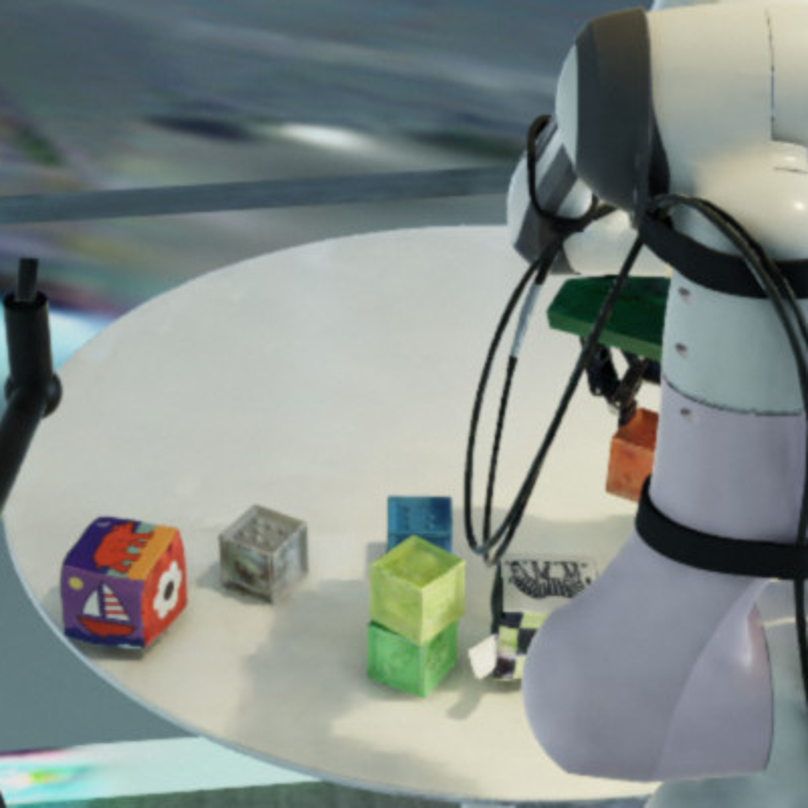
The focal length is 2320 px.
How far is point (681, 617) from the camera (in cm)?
125.9
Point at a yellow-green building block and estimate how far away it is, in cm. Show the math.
Location: (419, 588)
Opposite edges: (395, 632), (437, 547)
Apparent size = √((437 - 395)² + (632 - 547)²) = 95 px
Actual size ≈ 7.5 cm
Depth = focal length · actual size / apparent size = 2320 · 7.5 / 95 = 183.2 cm
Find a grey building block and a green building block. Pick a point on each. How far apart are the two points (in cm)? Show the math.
Grey building block: pixel (259, 536), depth ≈ 195.7 cm
Green building block: pixel (411, 669), depth ≈ 185.3 cm
Difference across the image ≈ 15.8 cm
Depth difference = 195.7 - 185.3 = 10.4 cm
Total distance = √(difference across the image² + depth difference²) = √(15.8² + 10.4²) = 18.9 cm
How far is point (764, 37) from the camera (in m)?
1.23
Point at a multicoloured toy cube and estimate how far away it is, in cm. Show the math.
Location: (126, 570)
Opposite edges: (123, 519), (123, 648)
Apparent size = 648 - 519 = 129 px
Actual size ≈ 10.7 cm
Depth = focal length · actual size / apparent size = 2320 · 10.7 / 129 = 192.4 cm
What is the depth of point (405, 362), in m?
2.29
